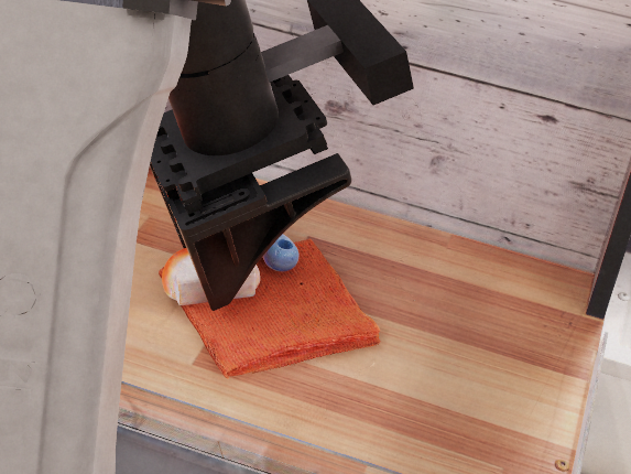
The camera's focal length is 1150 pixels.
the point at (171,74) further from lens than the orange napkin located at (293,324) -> No
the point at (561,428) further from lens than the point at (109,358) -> Yes
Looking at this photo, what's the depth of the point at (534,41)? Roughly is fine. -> 0.71 metres
